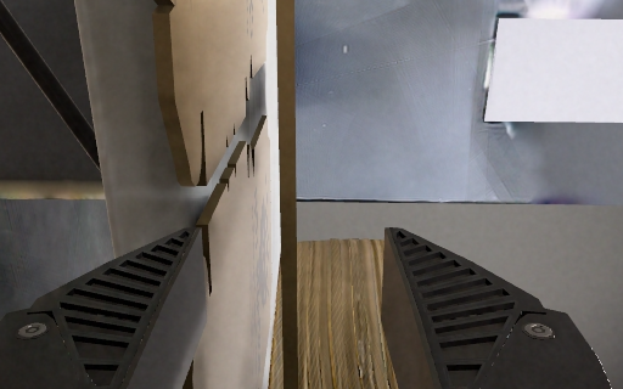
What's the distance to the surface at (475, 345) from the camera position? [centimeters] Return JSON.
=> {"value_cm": 10.2}
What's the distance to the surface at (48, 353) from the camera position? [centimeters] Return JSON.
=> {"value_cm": 9.9}
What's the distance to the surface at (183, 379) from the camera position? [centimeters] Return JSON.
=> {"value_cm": 13.0}
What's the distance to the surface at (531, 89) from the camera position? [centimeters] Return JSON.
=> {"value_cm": 84.7}
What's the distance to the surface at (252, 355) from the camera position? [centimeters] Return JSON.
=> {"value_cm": 39.1}
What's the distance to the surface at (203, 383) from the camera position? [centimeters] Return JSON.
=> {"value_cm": 20.9}
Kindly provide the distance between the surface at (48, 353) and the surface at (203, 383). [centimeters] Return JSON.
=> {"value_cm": 11.8}
